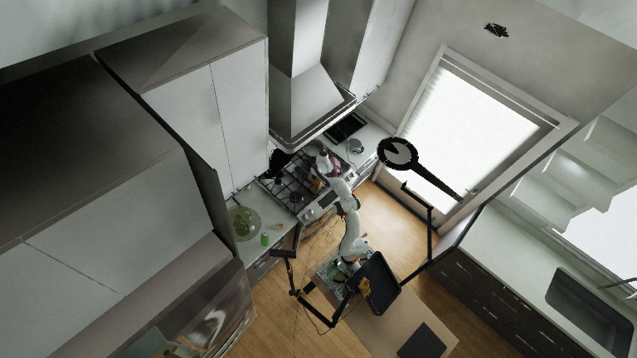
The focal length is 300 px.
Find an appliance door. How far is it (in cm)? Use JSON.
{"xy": [186, 321], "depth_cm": 138.2}
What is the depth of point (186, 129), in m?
1.405
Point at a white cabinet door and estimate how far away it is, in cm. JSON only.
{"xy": [383, 68], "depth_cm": 278.2}
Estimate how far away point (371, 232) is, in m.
3.676
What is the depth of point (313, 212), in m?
2.703
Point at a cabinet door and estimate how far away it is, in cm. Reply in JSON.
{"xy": [248, 110], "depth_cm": 165.7}
